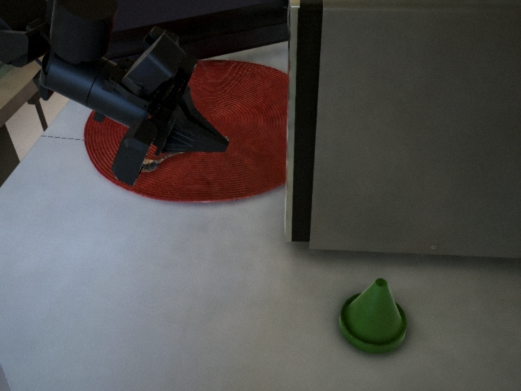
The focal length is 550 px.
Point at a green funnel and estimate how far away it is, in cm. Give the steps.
Pixel: (373, 316)
Edges: (356, 293), (389, 351)
Span in pixels = √((389 − 356)² + (351 − 293)²) = 67 px
Physical span ≈ 6.8 cm
Distance from the camera = focal length × physical span / span in pixels = 550 × 6.8 / 67 = 55.8 cm
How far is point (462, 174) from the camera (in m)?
0.529
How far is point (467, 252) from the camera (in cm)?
60.1
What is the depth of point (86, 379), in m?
0.527
